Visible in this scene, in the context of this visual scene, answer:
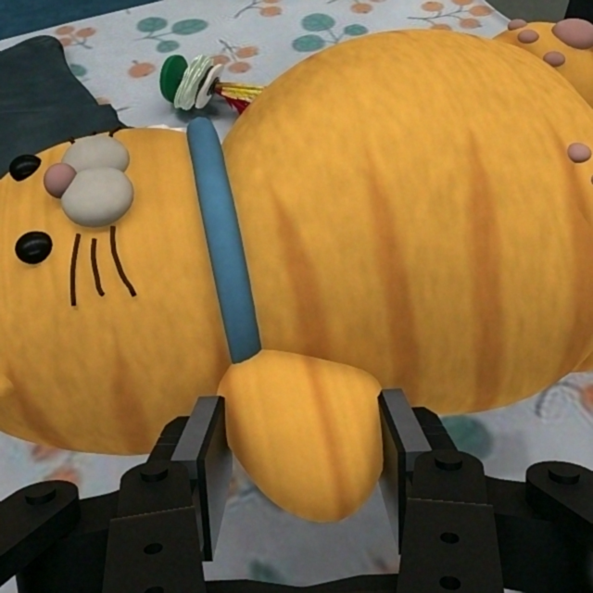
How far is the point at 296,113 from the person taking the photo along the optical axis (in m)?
0.153

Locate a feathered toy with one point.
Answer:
(204, 74)

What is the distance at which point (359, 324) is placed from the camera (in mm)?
142

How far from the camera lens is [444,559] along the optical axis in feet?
0.251

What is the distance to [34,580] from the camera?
0.102 metres

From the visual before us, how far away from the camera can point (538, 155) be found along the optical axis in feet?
0.475

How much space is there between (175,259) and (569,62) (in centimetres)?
13.7

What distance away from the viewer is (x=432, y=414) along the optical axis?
14.4 centimetres

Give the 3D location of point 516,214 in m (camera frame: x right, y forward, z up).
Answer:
(0.050, 0.141, 0.019)

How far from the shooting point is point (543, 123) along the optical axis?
14.9cm

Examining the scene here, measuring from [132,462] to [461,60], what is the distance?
250 mm

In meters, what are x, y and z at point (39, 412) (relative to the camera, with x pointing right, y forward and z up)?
(-0.065, 0.157, -0.029)

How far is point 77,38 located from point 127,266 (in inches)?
20.80

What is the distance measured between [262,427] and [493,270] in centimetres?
6.4

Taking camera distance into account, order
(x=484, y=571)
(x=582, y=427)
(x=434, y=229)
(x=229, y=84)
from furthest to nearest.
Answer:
(x=229, y=84)
(x=582, y=427)
(x=434, y=229)
(x=484, y=571)

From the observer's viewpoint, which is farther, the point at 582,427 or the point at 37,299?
the point at 582,427

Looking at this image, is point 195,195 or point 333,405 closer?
point 333,405

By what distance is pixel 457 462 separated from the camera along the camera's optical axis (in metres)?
0.108
